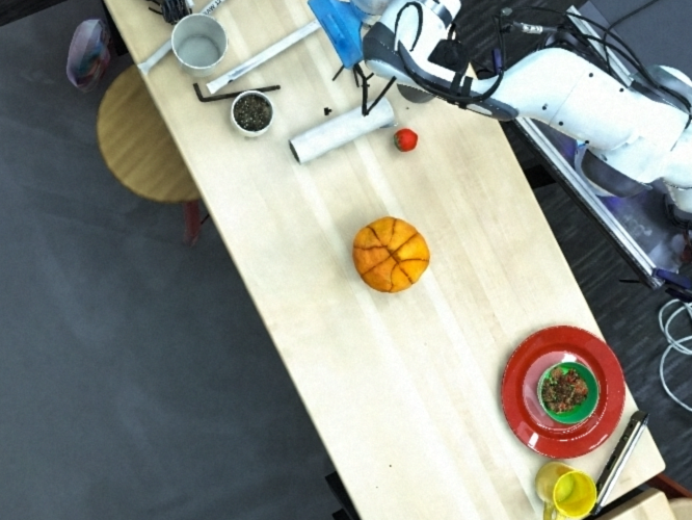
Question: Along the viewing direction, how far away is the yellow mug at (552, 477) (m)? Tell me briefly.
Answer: It's about 1.74 m away.

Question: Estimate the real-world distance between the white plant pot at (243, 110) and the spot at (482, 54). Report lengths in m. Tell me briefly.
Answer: Around 1.34 m.

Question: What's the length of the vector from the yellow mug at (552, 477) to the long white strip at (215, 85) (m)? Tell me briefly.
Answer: 0.98 m or so.

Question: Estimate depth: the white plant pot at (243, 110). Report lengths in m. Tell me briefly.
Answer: About 1.68 m.

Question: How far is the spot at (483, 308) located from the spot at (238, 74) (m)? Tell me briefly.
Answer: Straight line: 0.66 m.

